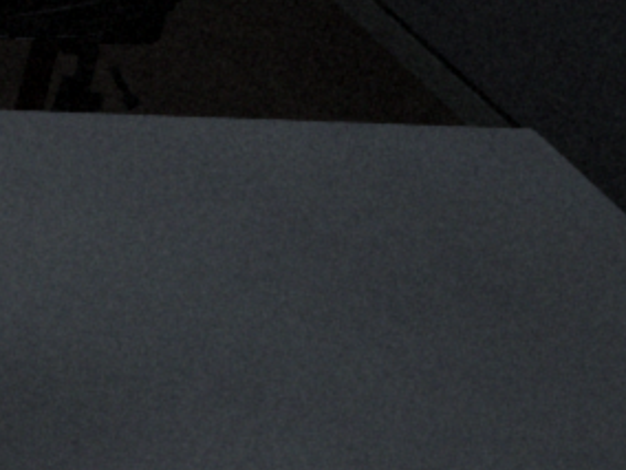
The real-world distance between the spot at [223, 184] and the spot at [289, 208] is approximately 4.2 cm.
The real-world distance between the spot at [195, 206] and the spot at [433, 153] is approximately 22.0 cm.
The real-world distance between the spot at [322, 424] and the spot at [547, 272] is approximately 26.5 cm.
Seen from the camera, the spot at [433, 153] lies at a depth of 127.9 cm.
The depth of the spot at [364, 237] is 114.6 cm.
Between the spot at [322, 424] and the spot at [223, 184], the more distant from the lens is the spot at [223, 184].
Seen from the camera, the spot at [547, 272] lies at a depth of 117.1 cm.
